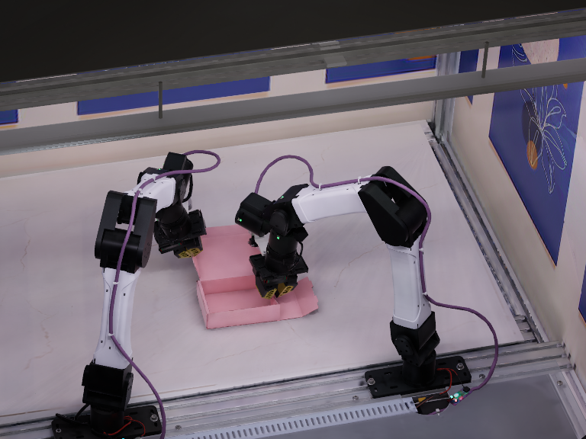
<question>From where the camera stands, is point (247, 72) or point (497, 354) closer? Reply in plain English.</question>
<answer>The closer one is point (247, 72).</answer>
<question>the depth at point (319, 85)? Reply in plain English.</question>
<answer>About 4.75 m.</answer>
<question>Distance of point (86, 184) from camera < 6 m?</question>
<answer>Yes</answer>
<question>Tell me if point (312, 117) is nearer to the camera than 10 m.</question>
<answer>Yes</answer>
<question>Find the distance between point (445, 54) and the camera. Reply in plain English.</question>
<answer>About 4.74 m.</answer>
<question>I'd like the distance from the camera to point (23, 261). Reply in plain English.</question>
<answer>Somewhere near 4.47 m.</answer>
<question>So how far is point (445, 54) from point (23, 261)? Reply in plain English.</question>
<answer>I get 1.02 m.</answer>
